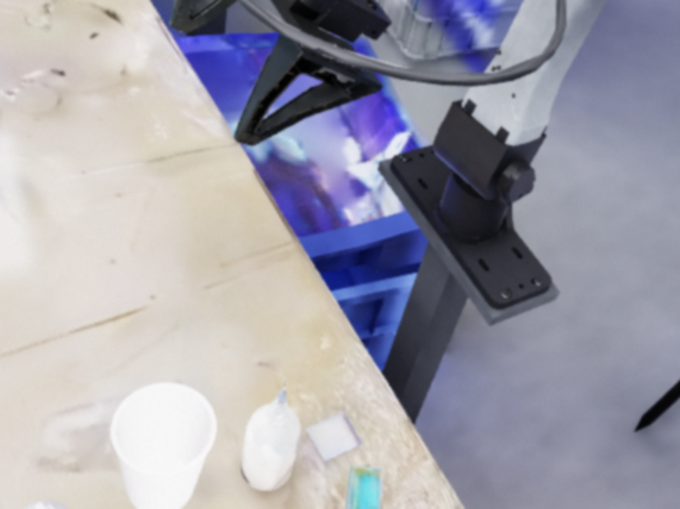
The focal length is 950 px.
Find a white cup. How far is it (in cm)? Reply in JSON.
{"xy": [170, 453], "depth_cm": 70.7}
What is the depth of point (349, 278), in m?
1.543
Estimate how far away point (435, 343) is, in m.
1.045
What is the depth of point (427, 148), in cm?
98.1
